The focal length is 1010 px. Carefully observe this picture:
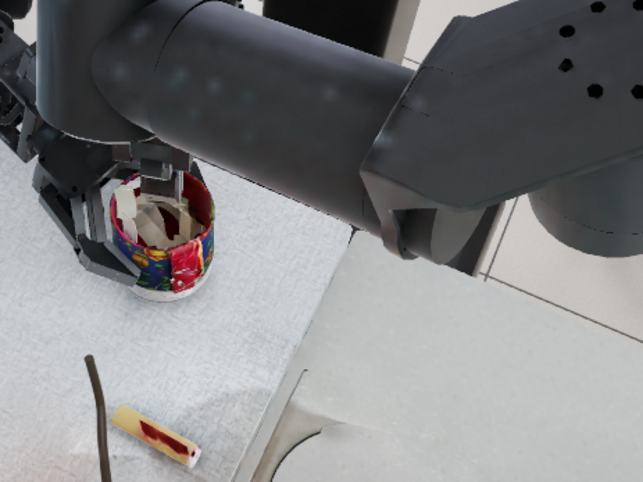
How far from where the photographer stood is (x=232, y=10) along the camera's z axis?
478 millimetres

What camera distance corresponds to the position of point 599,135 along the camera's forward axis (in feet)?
1.191

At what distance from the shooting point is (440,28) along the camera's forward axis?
206.0 cm

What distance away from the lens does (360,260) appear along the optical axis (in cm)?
90.0

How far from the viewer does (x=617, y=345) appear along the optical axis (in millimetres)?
889

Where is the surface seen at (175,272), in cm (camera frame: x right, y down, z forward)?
(-11.4, 2.5, 78.6)

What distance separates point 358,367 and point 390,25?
0.414 metres

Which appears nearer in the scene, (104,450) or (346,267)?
(104,450)

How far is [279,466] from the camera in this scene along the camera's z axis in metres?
0.796

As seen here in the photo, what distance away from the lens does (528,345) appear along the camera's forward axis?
0.878 metres

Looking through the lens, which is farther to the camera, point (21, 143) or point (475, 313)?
point (475, 313)

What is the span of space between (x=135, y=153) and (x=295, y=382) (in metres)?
0.255

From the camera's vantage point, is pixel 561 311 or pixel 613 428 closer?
pixel 613 428

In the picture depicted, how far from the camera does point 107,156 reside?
79.2cm

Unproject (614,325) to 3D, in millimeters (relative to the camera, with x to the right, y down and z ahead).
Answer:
(502, 145, 1760)

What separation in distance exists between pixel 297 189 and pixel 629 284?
1.464 meters

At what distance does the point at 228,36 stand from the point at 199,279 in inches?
15.11

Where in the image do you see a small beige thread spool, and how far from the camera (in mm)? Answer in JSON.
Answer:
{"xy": [192, 450], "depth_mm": 757}
